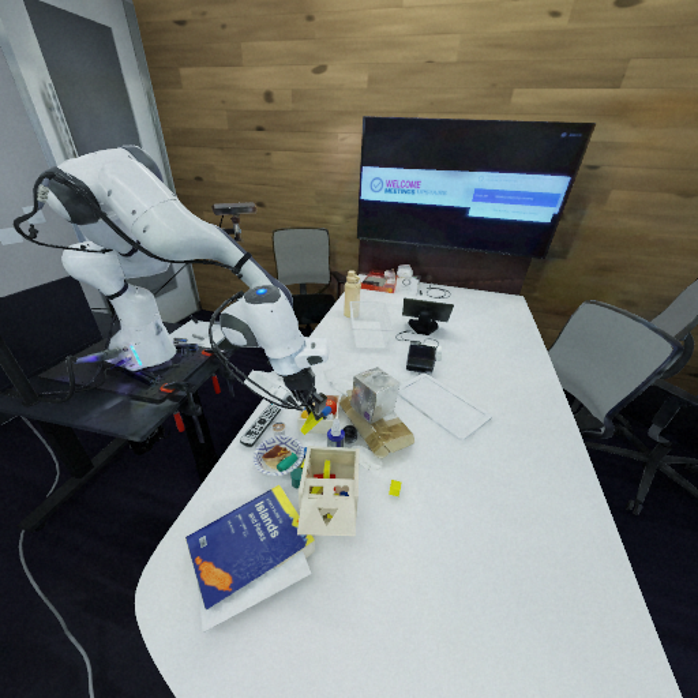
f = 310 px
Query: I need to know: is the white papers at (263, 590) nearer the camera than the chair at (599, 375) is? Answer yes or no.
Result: yes
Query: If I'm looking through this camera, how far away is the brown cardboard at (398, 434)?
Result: 101.7 centimetres
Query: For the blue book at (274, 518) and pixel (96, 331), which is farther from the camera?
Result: pixel (96, 331)
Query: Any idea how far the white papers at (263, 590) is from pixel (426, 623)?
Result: 33.9 centimetres
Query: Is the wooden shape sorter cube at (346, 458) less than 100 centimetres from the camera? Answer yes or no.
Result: yes
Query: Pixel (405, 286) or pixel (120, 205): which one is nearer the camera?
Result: pixel (120, 205)
